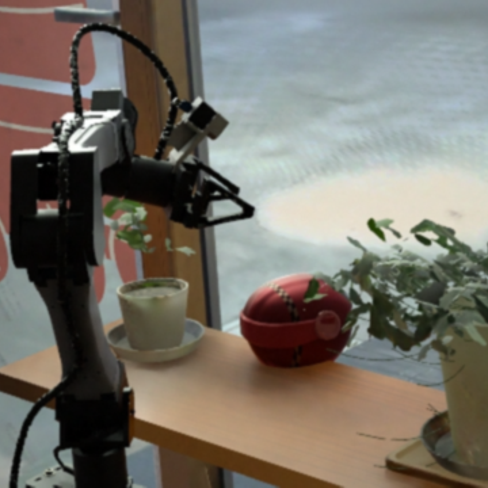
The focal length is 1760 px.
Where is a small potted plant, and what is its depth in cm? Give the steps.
Position in the image: (164, 321)
Edge pixels: (122, 314), (185, 314)
Size in the image = 185 - 122 = 63 px
Real size ≈ 9.1 cm
Distance = focal length · real size / size in the image = 1760 · 9.1 / 63 = 254.2 cm
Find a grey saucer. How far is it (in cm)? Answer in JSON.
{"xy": [193, 334], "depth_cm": 257.7}
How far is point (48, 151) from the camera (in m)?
1.89
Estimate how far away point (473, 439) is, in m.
2.06
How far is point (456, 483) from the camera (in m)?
2.04
